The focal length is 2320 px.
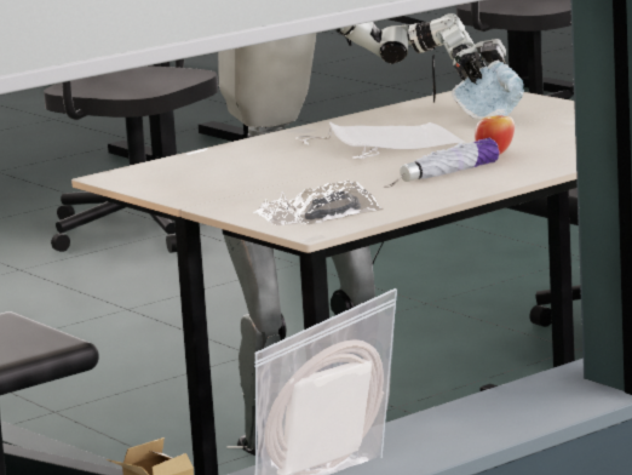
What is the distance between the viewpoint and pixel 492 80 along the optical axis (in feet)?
16.764

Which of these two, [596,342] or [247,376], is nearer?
[596,342]

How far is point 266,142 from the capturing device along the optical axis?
5076mm

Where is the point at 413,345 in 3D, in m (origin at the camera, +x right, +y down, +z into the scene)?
(0.255, 0.284, 6.082)

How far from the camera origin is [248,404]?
5.347 m

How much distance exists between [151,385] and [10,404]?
358mm

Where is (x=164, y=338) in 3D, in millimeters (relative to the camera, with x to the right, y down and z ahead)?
(-410, 273, 6277)

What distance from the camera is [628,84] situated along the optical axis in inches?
164.07

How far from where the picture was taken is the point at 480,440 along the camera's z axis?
4151 mm

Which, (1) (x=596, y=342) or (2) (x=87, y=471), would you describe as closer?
(1) (x=596, y=342)

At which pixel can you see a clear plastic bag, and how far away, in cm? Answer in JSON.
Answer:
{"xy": [349, 201], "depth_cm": 443.3}

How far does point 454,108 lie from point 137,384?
47.05 inches

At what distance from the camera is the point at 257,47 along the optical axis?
5147 mm

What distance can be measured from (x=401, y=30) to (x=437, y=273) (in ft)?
4.991

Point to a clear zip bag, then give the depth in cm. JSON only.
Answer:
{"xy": [337, 365], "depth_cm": 392.7}

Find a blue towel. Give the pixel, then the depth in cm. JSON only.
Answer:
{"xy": [480, 103], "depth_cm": 510.0}

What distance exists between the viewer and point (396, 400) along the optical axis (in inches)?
223.54

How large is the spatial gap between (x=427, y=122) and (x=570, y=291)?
1.787 ft

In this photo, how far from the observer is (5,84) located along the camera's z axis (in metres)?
3.571
